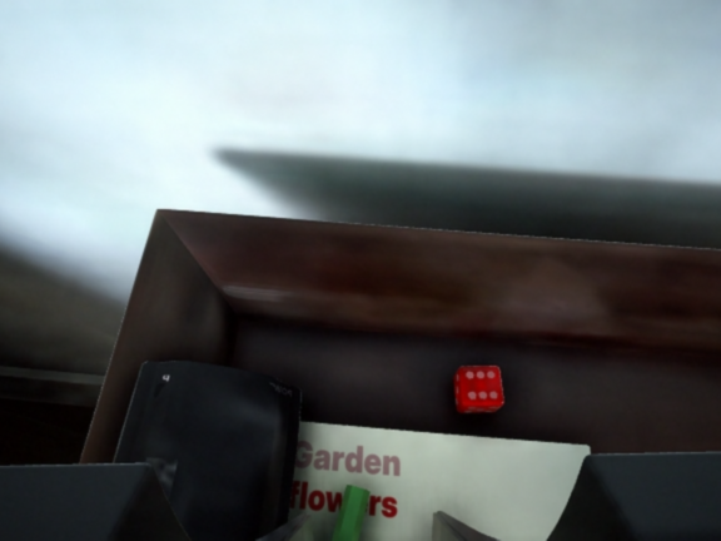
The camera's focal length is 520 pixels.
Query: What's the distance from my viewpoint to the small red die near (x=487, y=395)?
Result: Around 17.4 centimeters
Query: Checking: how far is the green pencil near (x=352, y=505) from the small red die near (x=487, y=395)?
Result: Around 5.6 centimeters
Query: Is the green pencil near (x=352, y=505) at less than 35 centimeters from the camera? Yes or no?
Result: Yes
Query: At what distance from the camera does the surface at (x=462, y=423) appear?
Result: Around 18.5 centimeters
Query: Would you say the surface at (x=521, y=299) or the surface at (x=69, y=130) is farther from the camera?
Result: The surface at (x=69, y=130)
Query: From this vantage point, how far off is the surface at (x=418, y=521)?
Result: Around 16.5 centimeters
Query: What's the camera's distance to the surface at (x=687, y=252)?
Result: Around 18.1 centimeters
